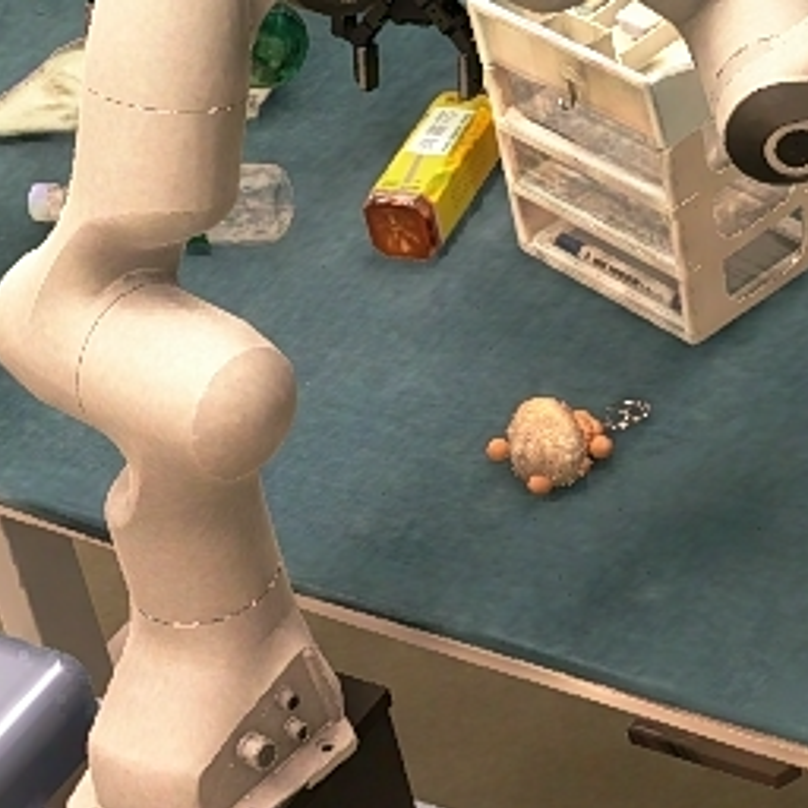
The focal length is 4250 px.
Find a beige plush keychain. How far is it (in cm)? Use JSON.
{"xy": [541, 462], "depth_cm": 319.2}
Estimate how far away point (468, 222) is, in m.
3.50
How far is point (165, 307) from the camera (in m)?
2.82
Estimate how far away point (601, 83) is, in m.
3.22
